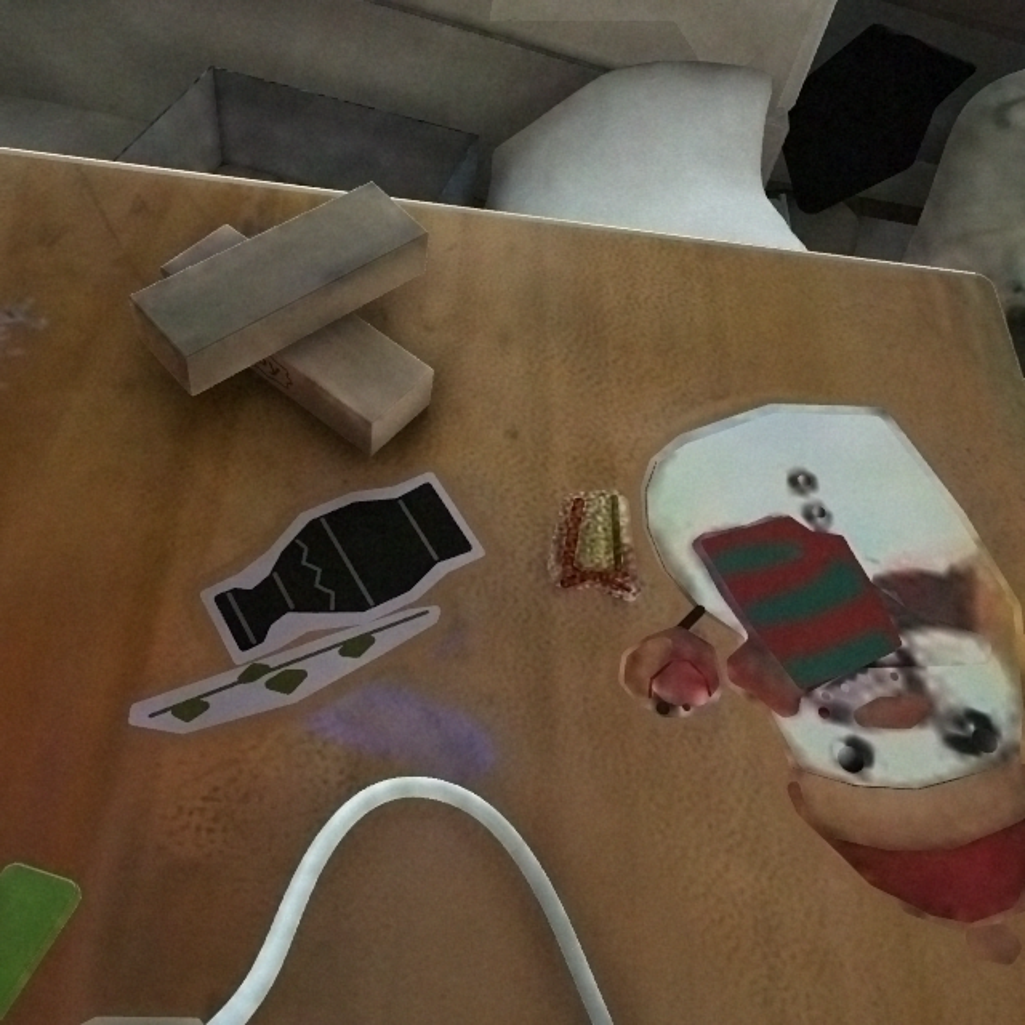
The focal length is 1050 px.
will need to grip the wooden plank at (194, 345), how wide is it
(in inches) Answer in a sentence.
I'd estimate 1.1 in.

Work out which of the wooden plank at (194, 345) and the white cable at (244, 1000) is closer to the camera. Tell me briefly.
Going with the white cable.

The wooden plank toy at (353, 364) is how far from the camera in inches? Answer in a sentence.
I'd say 10.6 in.

I need the actual distance from the wooden plank at (194, 345) to the white cable at (244, 1000), not the on-screen one. (in inches) Tell me briefly.
Somewhere around 6.3 in.

